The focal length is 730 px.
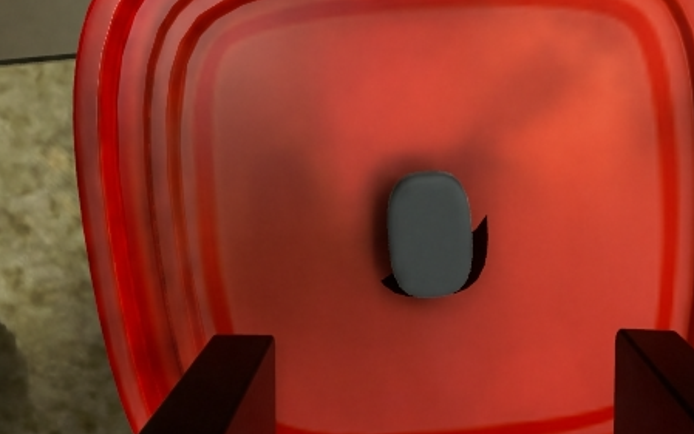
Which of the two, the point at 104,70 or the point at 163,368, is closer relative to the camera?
the point at 104,70

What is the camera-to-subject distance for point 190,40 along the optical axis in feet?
0.519

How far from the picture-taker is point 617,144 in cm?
16.0

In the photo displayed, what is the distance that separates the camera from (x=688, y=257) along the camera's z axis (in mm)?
166

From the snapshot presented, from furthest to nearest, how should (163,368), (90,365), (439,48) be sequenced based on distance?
(90,365)
(163,368)
(439,48)

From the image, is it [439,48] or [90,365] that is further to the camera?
[90,365]

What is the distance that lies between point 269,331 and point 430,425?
0.046m

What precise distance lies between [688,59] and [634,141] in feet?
0.070

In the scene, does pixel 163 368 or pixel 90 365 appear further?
pixel 90 365

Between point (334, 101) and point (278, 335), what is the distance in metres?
0.058

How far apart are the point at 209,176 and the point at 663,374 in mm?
116

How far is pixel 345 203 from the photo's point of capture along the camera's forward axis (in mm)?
167

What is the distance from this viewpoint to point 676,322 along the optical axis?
0.171m

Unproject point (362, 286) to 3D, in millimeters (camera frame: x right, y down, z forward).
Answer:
(4, 16, 173)

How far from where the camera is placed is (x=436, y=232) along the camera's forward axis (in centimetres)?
16.2

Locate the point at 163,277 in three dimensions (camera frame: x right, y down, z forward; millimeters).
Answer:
(-42, 14, 172)

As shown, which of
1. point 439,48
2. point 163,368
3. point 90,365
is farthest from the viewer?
point 90,365

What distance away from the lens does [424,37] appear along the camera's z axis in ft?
0.513

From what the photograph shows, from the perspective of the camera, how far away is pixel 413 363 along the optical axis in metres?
0.178

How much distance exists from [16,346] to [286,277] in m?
0.120

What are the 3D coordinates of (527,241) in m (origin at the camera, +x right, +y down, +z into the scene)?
(0.042, 0.006, 0.167)

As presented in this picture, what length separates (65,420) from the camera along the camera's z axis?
0.252 meters

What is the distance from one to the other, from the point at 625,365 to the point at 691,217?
0.093m
